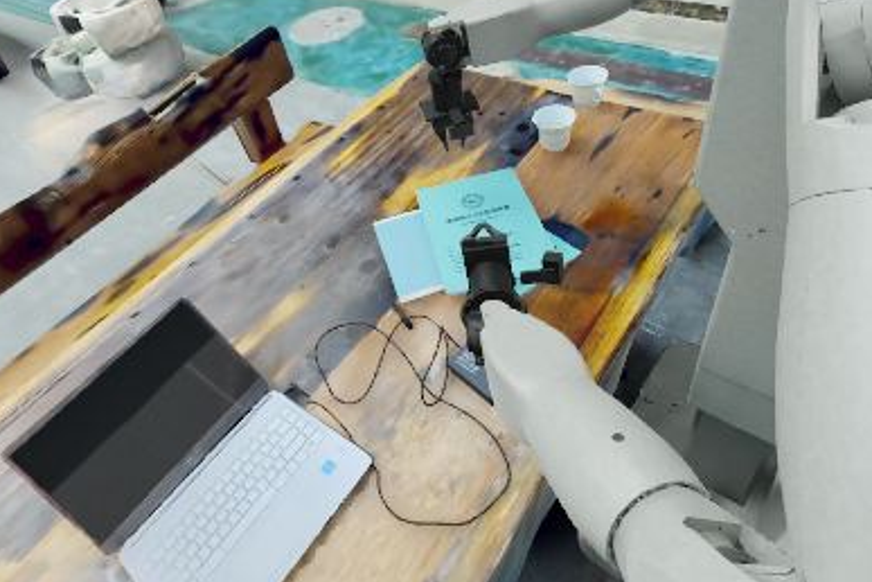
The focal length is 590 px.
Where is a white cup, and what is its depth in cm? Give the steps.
Position in the image: (589, 91)
Edge pixels: (588, 65), (588, 108)
Apparent span = 108 - 65 = 43 px
Physical span ≈ 10.5 cm
Distance = focal length × physical span / apparent span = 590 × 10.5 / 43 = 144.1 cm
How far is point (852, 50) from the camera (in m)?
0.370
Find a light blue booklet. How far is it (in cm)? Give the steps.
Position in the image: (406, 256)
Edge pixels: (387, 263), (432, 248)
Apparent span = √((432 - 387)² + (263 - 248)²) = 47 px
Physical span ≈ 9.1 cm
Distance = focal length × physical span / apparent span = 590 × 9.1 / 47 = 114.2 cm
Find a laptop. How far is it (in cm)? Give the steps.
Position in the image: (163, 395)
Edge pixels: (100, 365), (292, 567)
Apparent span = √((292 - 100)² + (567 - 365)²) = 279 px
Physical span ≈ 40.2 cm
Distance = focal length × physical span / apparent span = 590 × 40.2 / 279 = 85.0 cm
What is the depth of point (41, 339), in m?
1.613
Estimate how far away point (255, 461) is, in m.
0.888
